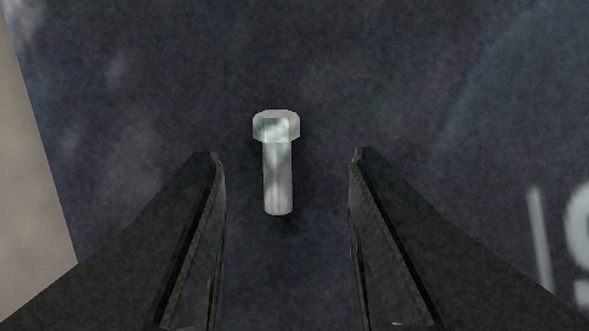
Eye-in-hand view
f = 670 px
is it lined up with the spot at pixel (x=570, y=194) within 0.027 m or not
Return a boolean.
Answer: false
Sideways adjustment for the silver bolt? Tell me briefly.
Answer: 0.003 m to the left, approximately.
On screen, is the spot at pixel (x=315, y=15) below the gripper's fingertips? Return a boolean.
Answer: False.
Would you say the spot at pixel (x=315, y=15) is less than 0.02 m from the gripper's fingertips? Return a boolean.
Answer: false
